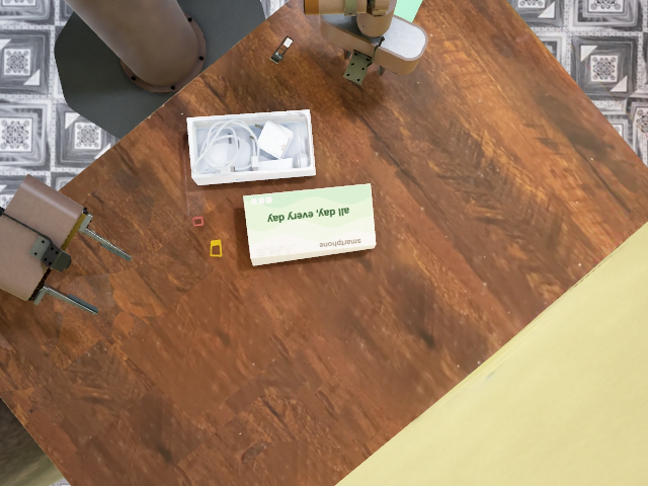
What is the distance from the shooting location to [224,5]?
6.152ft

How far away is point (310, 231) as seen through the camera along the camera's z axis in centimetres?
112.3

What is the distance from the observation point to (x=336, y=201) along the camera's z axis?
3.692ft

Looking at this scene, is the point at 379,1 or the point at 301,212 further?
the point at 301,212

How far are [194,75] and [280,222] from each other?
0.86 metres

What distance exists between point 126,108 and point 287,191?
89.0 cm

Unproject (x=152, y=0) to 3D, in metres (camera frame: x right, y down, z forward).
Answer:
(-0.316, -0.446, 1.410)

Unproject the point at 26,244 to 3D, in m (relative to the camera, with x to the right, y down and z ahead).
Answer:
(-0.383, 0.002, 0.987)

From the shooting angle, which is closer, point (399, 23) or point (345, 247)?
point (399, 23)

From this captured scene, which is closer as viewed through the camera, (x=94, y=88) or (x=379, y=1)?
(x=379, y=1)

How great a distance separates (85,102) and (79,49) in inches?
5.24

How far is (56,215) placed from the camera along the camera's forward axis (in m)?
0.99

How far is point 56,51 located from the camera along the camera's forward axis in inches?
73.72

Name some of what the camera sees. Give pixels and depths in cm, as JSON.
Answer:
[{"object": "white charger plug", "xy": [282, 137], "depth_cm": 114.9}, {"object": "white charging cable", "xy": [255, 157], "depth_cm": 114.9}]

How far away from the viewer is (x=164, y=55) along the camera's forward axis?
65.00 inches

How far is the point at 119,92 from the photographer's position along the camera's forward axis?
1.87m

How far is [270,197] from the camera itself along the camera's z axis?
1.13m

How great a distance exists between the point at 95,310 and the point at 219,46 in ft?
3.32
